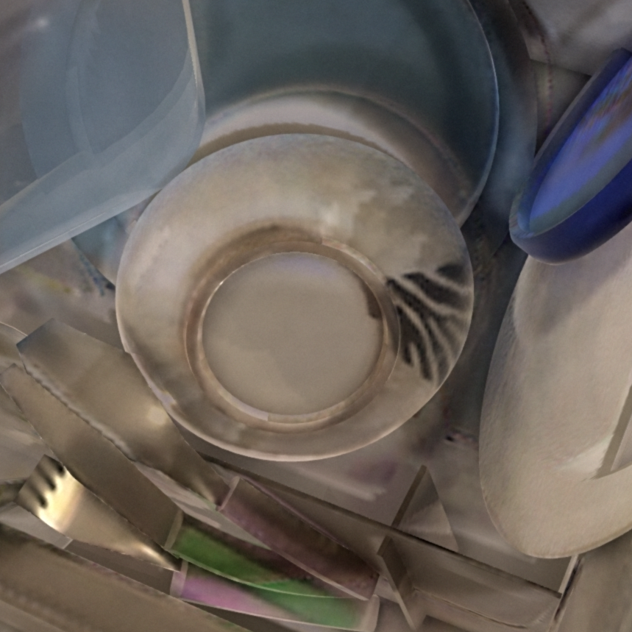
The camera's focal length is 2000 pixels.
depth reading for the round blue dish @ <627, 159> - 69.3cm.
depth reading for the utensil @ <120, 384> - 68.3cm.
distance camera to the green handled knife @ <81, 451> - 67.3cm.
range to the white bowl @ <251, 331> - 67.5cm.
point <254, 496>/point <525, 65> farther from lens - Point <525, 65>.
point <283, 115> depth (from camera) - 74.4cm.
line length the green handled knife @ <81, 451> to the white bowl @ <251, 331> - 7.0cm.
